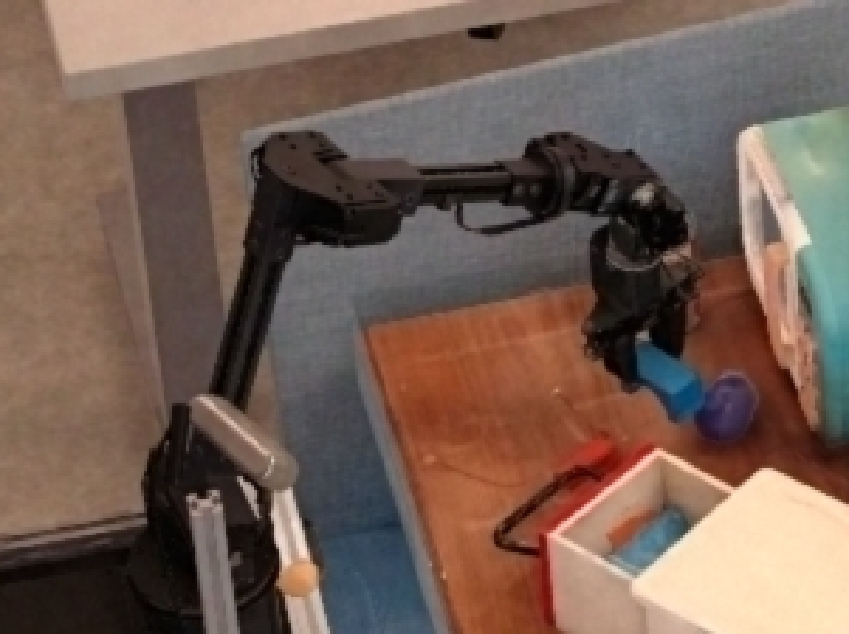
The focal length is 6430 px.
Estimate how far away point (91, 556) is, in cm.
451.4
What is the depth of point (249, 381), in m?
4.241
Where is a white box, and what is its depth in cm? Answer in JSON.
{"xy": [729, 621], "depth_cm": 425.1}
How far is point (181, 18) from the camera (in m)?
4.833
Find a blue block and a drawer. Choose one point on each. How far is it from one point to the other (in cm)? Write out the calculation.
Blue block: pixel (683, 381), depth ~ 446.7 cm
Drawer: pixel (571, 607), depth ~ 437.4 cm
Offset across the image ~ 17.3 cm
Depth offset = 446.7 - 437.4 = 9.3 cm
Total distance = sqrt(offset across the image**2 + depth offset**2) = sqrt(17.3**2 + 9.3**2) = 19.6 cm
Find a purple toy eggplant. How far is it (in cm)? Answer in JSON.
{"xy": [723, 409], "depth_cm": 450.6}
